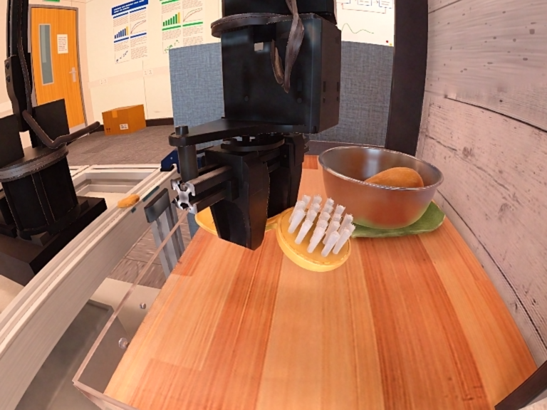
I'd like the distance from the camera to point (456, 124). Tell me briefly. Answer: The camera is 0.222 m from point (456, 124).
Q: distance between the yellow brush seen at (313, 244) and point (117, 171)? Tell me briefly. Answer: About 0.410 m apart.
Which of the yellow brush seen at (313, 244) and point (236, 329) is at the greater distance from the camera? Tell me briefly. Answer: The more distant is point (236, 329).
Quick one: point (5, 237) or point (117, 171), which is farther out from the camera? Tell me briefly. Answer: Point (117, 171), by depth.
which of point (53, 376) and point (379, 381) does the camera see from farther away
Tell me briefly. Answer: The more distant is point (53, 376).
what's the real distance point (456, 124) to point (379, 381)
Tell me briefly. Answer: About 0.244 m apart.
